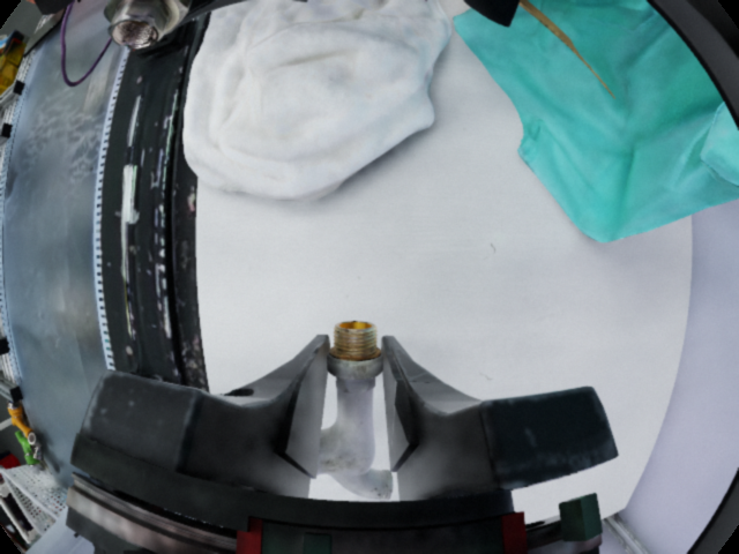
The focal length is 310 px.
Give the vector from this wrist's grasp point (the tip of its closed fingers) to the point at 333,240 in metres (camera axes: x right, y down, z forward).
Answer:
(-0.028, -0.060, 0.147)

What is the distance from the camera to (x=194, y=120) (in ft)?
0.795

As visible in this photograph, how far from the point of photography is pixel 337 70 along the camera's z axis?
0.200m

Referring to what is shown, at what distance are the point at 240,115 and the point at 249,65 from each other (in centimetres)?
4.9

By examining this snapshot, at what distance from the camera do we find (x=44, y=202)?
272 millimetres

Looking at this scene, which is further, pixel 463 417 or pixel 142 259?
pixel 142 259

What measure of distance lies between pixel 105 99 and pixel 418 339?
1.711ft

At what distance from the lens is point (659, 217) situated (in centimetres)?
17.1

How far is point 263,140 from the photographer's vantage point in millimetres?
219

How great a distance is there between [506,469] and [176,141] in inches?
15.60

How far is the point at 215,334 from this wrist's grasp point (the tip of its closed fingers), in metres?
0.223

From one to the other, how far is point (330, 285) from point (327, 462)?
7.15 inches

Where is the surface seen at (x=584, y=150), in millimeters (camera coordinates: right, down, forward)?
(253, -148, 277)

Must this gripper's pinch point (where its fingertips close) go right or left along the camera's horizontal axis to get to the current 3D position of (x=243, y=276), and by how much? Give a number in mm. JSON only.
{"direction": "left", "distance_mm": 121}

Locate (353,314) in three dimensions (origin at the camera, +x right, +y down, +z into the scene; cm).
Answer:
(-1.5, 3.6, 29.5)

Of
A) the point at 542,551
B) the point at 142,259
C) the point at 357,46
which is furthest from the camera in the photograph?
the point at 142,259

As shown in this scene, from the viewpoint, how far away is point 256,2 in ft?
0.815

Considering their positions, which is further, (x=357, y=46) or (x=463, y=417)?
(x=357, y=46)

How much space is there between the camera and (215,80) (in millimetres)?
249

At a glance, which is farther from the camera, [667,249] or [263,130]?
[667,249]

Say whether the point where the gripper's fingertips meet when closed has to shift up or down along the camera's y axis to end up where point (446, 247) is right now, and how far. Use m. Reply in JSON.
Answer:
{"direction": "up", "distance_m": 0.054}

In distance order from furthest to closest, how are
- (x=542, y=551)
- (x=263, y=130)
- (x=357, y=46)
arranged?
(x=263, y=130) > (x=357, y=46) > (x=542, y=551)

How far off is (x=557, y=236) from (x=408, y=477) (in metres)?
0.303

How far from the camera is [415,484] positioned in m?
0.071

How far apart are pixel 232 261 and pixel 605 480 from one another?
0.646m

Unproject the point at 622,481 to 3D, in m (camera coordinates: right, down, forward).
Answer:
(0.457, 0.369, 0.327)

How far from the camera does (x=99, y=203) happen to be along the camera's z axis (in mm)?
277
